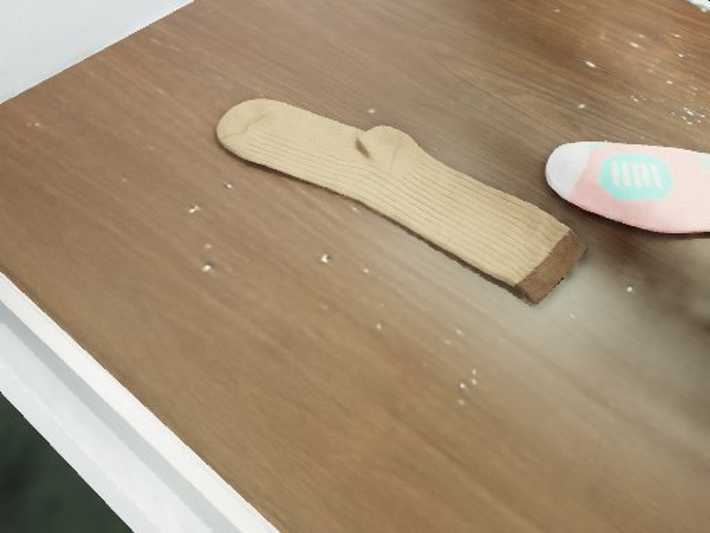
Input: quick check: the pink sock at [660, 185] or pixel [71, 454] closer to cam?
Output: pixel [71, 454]
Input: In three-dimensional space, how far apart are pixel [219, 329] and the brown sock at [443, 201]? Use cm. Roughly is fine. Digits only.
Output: 20
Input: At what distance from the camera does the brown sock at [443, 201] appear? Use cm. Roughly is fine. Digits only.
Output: 50
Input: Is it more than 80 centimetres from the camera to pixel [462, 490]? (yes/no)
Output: no
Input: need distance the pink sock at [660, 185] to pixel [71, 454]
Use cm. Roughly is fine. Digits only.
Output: 48
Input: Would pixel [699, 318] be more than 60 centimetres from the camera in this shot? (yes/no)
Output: no
